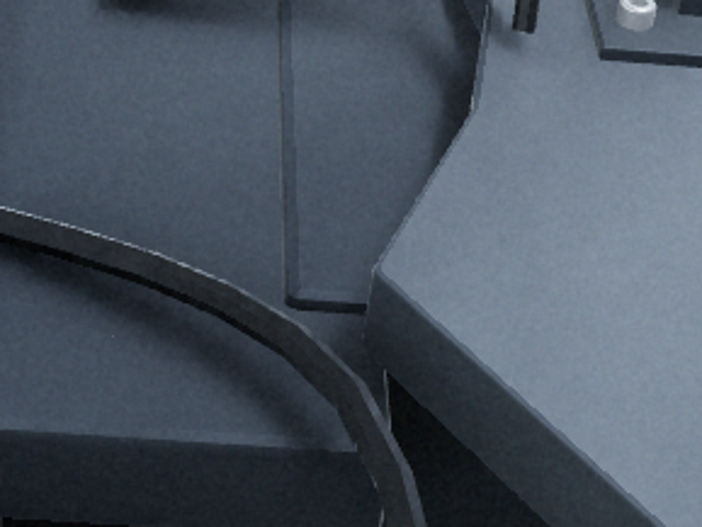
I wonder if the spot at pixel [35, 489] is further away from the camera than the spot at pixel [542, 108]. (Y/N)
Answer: N
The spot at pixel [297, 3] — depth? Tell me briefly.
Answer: About 53.9 cm.
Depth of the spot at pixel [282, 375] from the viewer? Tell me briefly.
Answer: Looks like 42.6 cm.
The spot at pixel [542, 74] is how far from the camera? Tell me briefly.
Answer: Roughly 48.7 cm.
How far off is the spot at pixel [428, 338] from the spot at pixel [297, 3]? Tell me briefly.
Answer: roughly 15.2 cm
